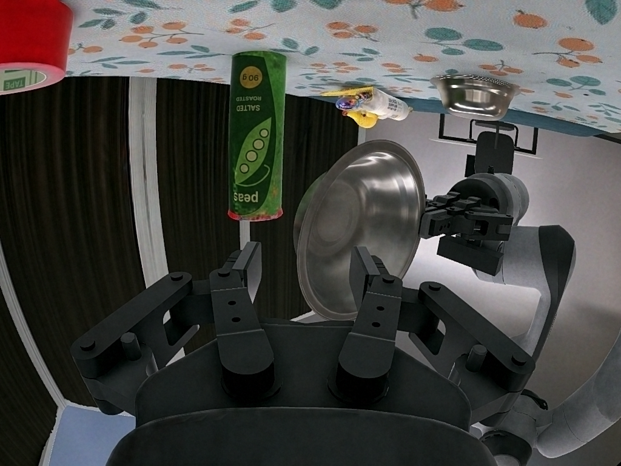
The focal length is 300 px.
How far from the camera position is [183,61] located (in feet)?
1.01

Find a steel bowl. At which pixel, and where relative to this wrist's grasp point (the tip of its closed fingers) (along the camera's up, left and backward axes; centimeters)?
(485, 103), offset (17.7, -22.0, -14.8)

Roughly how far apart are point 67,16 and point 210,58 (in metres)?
0.21

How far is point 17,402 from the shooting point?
43.3 cm

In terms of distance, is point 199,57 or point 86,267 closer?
point 199,57

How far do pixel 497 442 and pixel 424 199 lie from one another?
0.50m

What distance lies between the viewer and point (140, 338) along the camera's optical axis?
0.08m

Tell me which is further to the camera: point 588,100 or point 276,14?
point 588,100

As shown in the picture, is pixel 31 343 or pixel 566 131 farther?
pixel 31 343

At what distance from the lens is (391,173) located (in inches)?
8.77

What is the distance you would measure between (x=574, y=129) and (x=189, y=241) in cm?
99.0

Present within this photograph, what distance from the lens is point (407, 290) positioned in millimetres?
118

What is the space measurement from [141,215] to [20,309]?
54.0 centimetres

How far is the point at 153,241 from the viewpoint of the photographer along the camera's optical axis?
593 mm

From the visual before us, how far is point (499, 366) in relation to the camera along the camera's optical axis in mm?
68

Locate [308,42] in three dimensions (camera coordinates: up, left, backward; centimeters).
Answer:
(18.6, 0.2, -25.3)

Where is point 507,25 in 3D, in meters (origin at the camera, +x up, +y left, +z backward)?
(0.142, -0.135, -0.139)

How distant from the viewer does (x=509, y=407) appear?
66mm
